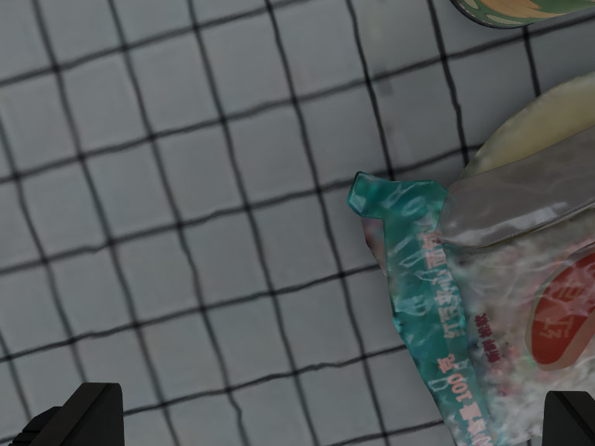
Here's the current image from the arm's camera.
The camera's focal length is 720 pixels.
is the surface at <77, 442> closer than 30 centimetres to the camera Yes
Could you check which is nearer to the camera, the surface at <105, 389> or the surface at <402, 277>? The surface at <105, 389>
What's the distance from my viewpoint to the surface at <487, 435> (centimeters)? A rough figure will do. Around 35 centimetres
